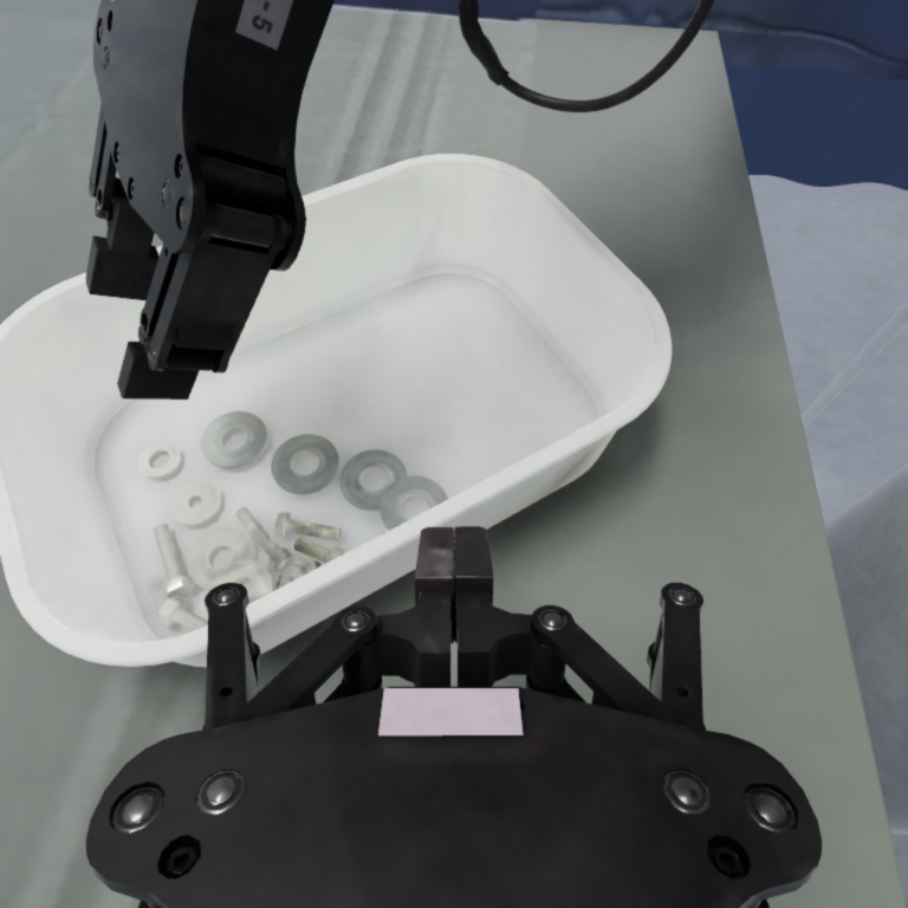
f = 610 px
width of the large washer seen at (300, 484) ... 29 millimeters
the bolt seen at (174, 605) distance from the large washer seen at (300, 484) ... 67 millimeters
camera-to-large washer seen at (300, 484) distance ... 258 millimeters
